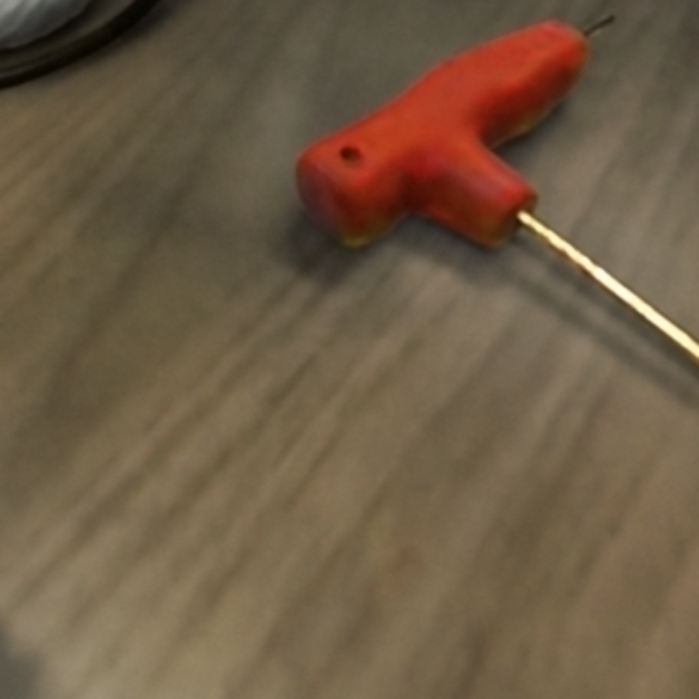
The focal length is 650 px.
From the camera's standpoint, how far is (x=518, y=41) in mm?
123

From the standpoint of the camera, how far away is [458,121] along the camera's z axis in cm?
11.2

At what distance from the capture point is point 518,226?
0.11 m

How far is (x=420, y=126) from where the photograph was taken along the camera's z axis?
0.11 meters

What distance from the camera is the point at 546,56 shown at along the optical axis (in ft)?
0.40

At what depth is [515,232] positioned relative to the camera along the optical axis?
0.374 feet

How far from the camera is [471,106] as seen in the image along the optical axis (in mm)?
114

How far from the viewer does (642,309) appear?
103 millimetres

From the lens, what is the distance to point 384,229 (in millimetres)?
111
